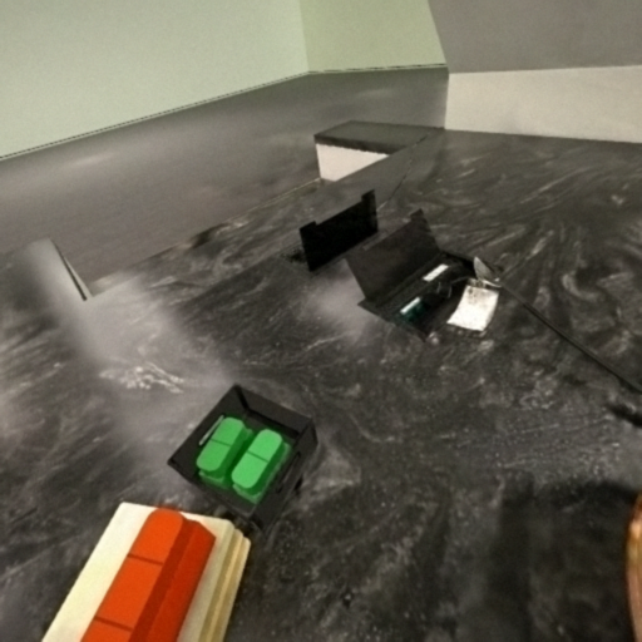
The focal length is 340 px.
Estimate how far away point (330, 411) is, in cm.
41.2
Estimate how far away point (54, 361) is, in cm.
56.3
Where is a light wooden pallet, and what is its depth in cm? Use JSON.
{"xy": [203, 613], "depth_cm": 24.2}
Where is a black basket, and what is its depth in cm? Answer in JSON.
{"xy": [251, 410], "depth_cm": 42.5}
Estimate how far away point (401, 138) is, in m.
1.22
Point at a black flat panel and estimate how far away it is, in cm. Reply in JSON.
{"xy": [317, 247], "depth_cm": 63.6}
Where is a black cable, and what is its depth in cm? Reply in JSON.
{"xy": [475, 315], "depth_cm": 48.2}
